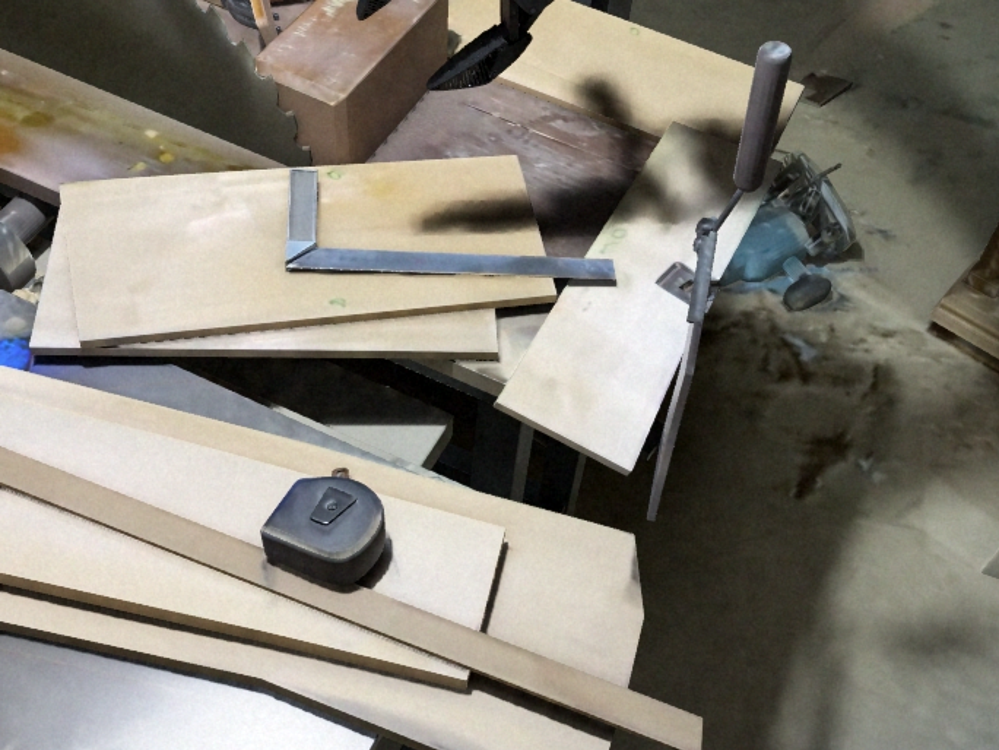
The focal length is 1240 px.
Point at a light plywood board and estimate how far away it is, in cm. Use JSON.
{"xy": [194, 225], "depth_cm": 120.5}
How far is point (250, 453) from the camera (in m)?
1.072
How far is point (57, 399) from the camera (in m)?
1.083
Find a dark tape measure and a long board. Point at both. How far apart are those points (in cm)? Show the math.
Dark tape measure: pixel (317, 528), depth ≈ 96.3 cm
Long board: pixel (133, 572), depth ≈ 97.3 cm
Gap across the image ≈ 15.1 cm
Depth gap = 97.3 − 96.3 = 1.0 cm
Distance = √(gap across the image² + depth gap²) = √(15.1² + 1.0²) = 15.1 cm
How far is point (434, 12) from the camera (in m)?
1.338
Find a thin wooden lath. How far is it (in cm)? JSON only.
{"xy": [124, 510], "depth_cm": 99.7}
